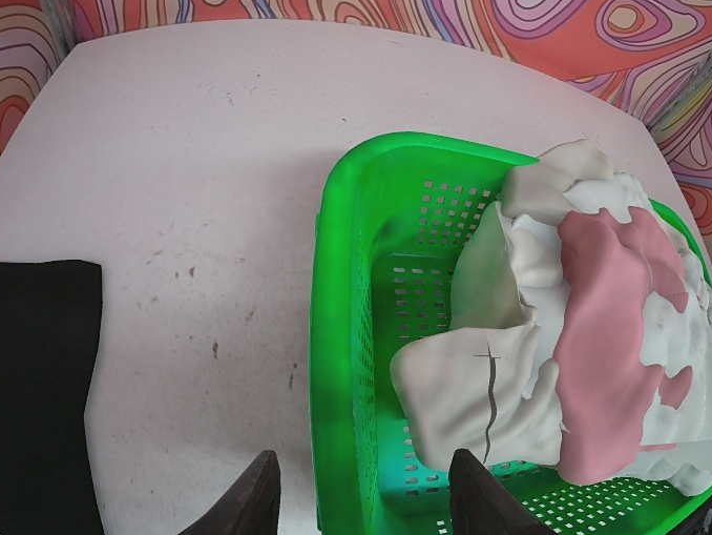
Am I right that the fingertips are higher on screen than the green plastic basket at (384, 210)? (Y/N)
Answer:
N.
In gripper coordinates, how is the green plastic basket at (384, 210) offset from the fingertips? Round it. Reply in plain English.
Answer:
In gripper coordinates, the offset from the fingertips to the green plastic basket at (384, 210) is 0.01 m to the right, 0.04 m up and 0.16 m forward.
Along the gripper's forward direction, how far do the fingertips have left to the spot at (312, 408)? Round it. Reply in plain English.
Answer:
Measured along the approach axis, the fingertips are short of the spot at (312, 408) by 0.03 m.
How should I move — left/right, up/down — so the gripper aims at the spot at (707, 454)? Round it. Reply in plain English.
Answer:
The sideways and vertical offset from the gripper's axis to the spot at (707, 454) is 0.25 m to the right and 0.07 m down.
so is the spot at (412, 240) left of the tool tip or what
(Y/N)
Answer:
N
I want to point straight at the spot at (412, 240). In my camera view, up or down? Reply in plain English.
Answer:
To line up on the spot at (412, 240), the camera view shows the gripper should go up.
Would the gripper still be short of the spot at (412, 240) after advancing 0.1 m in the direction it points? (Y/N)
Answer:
Y
